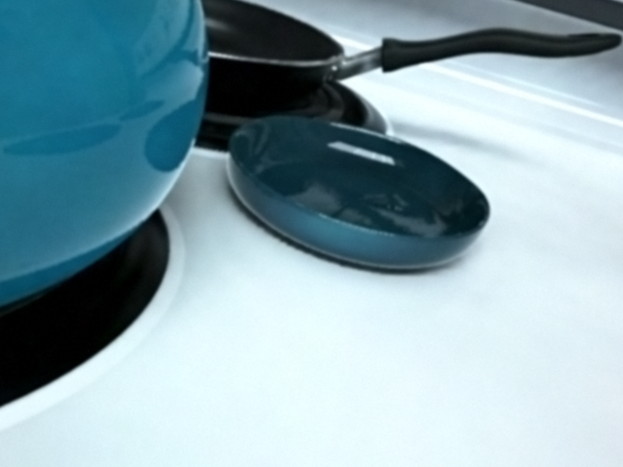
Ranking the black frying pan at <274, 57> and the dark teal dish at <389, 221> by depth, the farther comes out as the black frying pan.
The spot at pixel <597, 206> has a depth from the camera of 0.375 m.
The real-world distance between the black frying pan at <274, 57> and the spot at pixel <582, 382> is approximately 0.324 m.
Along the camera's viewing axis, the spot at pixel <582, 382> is 0.202 m out.
